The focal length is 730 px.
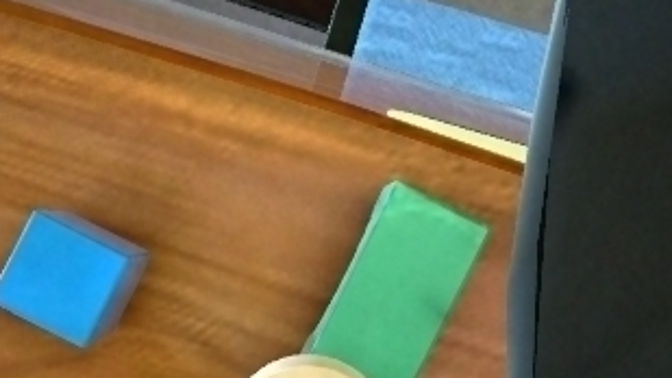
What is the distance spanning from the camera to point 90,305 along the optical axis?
0.20m

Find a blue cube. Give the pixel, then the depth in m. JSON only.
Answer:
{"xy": [75, 263], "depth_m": 0.199}

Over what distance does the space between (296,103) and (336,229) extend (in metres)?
0.04

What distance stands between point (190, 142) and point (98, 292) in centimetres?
5.8

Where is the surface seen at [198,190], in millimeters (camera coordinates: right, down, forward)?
(-44, 1, 230)

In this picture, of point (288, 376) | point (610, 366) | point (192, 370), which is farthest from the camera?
point (192, 370)

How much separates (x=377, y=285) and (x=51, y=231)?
92 millimetres

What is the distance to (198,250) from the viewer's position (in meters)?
0.23

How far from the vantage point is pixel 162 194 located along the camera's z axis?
23.0cm

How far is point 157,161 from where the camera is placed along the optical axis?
0.23m

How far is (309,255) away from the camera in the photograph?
23.0cm

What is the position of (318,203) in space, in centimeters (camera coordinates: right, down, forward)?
(-0.6, 0.5, 23.1)

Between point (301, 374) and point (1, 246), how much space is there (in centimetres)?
11.8

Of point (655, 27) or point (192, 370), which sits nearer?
point (655, 27)

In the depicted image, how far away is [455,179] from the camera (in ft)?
0.77

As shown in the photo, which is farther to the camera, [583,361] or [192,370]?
[192,370]

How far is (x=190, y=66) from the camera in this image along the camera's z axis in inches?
9.15

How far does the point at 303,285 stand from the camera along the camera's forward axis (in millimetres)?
230
